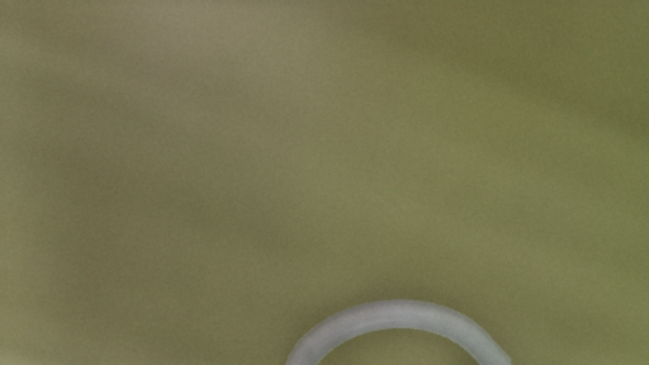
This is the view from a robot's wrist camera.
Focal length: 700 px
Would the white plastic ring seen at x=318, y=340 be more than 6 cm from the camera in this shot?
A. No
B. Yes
B
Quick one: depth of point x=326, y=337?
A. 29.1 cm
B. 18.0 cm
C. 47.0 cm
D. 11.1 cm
D
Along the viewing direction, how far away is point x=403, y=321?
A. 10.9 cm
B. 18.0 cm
A
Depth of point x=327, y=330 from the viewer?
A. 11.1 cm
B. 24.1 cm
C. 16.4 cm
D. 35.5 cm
A
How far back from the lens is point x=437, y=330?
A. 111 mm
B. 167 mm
A
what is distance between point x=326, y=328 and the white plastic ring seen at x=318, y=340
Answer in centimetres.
0.2 cm
